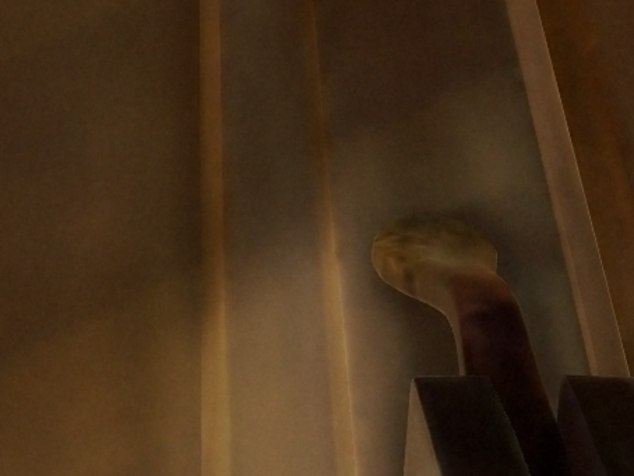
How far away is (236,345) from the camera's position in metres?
0.213

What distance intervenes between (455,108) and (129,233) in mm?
51

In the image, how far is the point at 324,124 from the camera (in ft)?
0.786

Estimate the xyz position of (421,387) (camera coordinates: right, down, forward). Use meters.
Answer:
(0.010, 0.014, 0.161)

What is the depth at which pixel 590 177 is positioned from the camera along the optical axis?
280mm

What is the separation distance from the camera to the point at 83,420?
0.208 meters

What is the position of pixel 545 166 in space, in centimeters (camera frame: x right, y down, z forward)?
(3.2, -1.0, 23.8)

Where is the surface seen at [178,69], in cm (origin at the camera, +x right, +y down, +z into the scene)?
(-2.2, -2.7, 26.4)

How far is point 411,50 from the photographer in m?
0.254

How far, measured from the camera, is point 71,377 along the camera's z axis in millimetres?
214

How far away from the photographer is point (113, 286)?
0.744 feet

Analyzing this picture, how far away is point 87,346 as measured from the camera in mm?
218

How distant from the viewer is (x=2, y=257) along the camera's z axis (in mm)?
229
